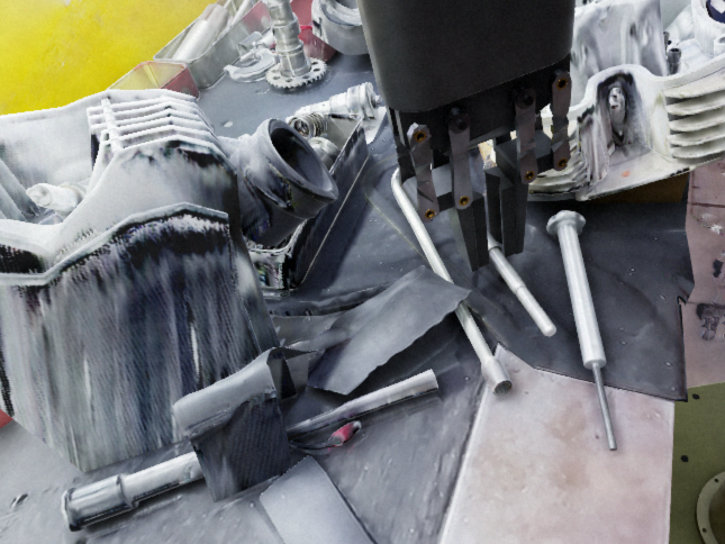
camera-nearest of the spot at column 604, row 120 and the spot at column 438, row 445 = spot at column 438, row 445
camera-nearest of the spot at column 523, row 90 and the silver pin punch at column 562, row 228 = spot at column 523, row 90
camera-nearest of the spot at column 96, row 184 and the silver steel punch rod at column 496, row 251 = spot at column 96, row 184
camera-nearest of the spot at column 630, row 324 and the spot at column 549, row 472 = spot at column 549, row 472
